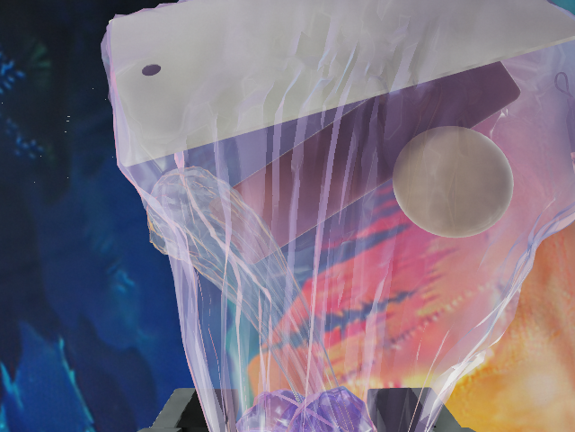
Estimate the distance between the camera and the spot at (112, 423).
24 cm from the camera.
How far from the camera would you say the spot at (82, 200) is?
23 cm or so.
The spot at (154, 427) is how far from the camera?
Its depth is about 7 cm.
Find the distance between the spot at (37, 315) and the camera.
It's roughly 23 cm from the lens.
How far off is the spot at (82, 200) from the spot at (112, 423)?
Looks like 15 cm.
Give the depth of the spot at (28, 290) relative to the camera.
It's about 23 cm away.
